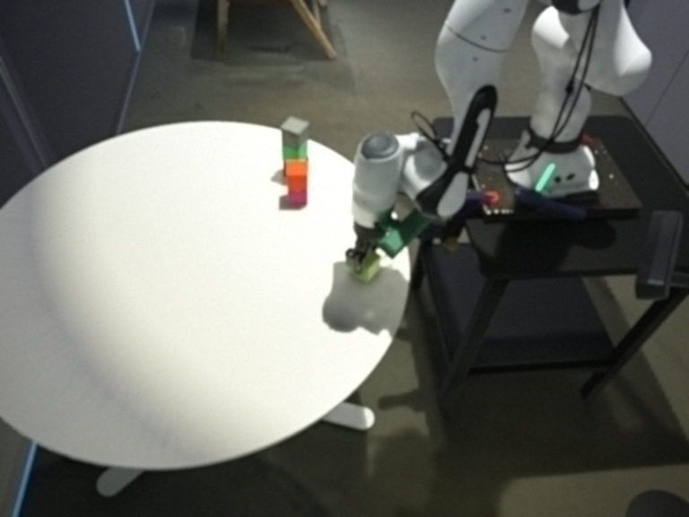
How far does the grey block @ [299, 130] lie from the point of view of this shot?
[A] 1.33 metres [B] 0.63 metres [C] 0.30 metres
A
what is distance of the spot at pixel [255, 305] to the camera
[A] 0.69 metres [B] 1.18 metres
B
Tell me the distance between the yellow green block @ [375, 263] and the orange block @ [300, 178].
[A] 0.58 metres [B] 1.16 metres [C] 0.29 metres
C
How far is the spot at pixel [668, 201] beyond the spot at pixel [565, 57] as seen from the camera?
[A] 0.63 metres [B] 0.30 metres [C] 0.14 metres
B
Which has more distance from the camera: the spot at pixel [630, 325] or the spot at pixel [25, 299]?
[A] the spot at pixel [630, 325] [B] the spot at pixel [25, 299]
A
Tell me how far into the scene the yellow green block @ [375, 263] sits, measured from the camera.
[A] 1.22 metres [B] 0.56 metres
A
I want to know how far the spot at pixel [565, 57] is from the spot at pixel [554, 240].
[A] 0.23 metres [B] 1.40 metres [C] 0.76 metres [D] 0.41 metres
D
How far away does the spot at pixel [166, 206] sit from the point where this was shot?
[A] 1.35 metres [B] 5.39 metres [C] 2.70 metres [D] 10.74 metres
A
